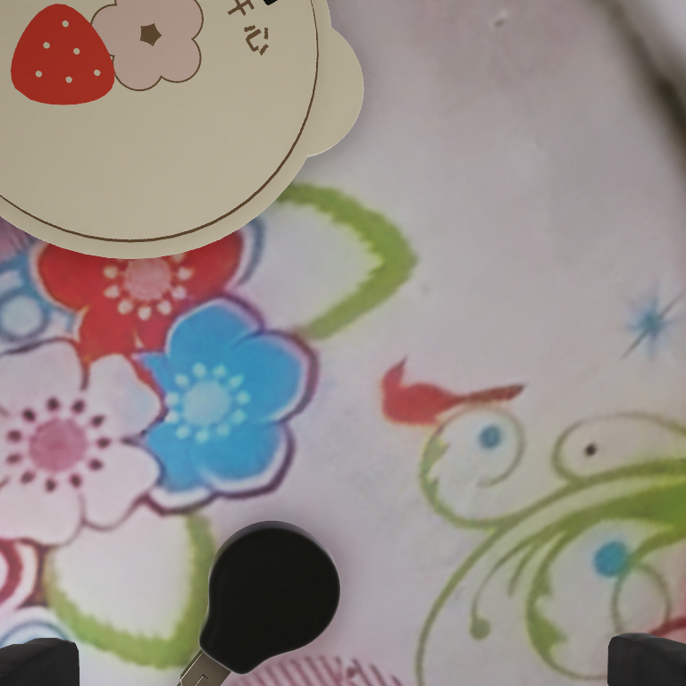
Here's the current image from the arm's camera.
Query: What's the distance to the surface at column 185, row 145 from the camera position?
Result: 0.148 meters.
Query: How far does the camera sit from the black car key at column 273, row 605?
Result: 0.162 meters.
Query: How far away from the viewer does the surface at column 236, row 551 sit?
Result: 0.160 meters.
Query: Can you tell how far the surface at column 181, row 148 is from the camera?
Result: 0.148 meters.
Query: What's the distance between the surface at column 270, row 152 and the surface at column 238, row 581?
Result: 0.087 meters.
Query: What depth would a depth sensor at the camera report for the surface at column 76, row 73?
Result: 0.143 meters.
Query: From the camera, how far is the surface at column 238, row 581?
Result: 0.161 meters.
